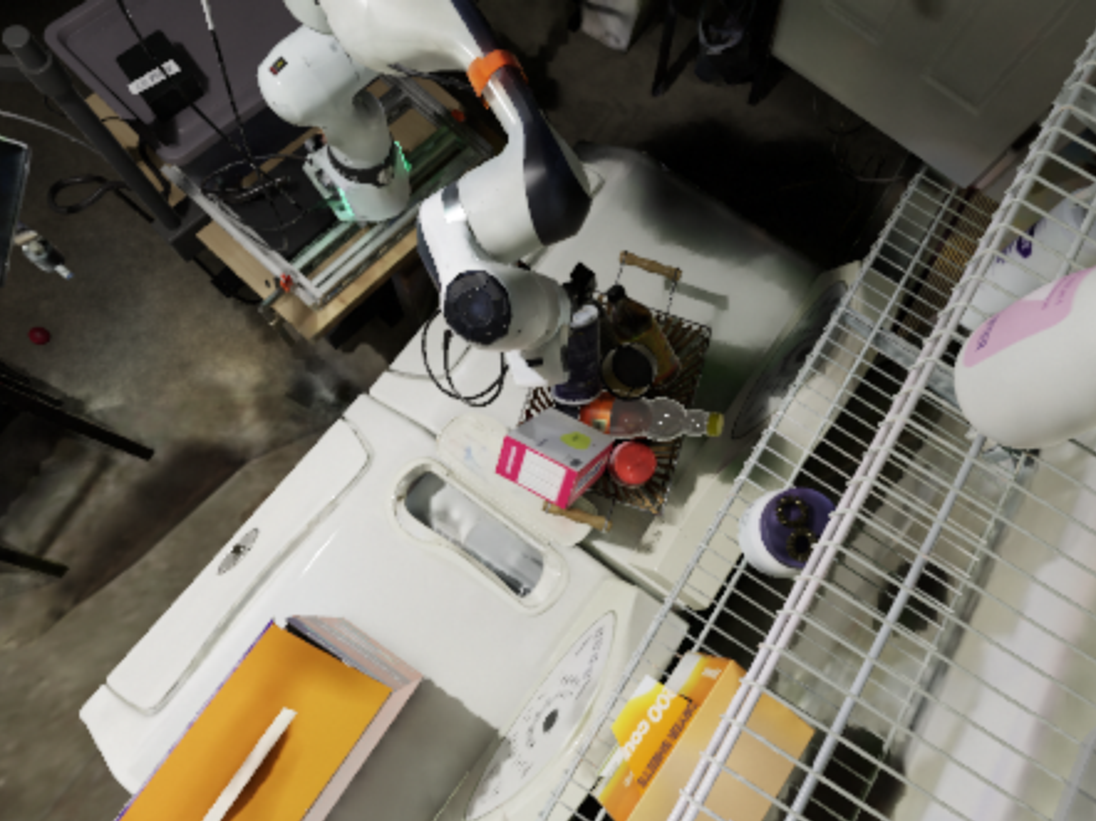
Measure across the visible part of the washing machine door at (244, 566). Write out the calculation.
Actual span ≈ 53.5 cm
Endpoints: (126, 699), (359, 439)
Apparent span = sqrt((359 - 126)^2 + (699 - 439)^2) = 349 px
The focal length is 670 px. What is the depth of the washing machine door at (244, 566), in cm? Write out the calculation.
Distance = focal length * actual span / apparent span = 670 * 53.5 / 349 = 102.7 cm
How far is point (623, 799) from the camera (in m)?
0.638
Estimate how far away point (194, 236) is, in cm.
138.0
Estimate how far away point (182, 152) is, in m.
1.237
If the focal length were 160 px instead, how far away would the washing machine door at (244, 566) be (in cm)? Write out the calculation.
Distance = focal length * actual span / apparent span = 160 * 53.5 / 349 = 24.5 cm
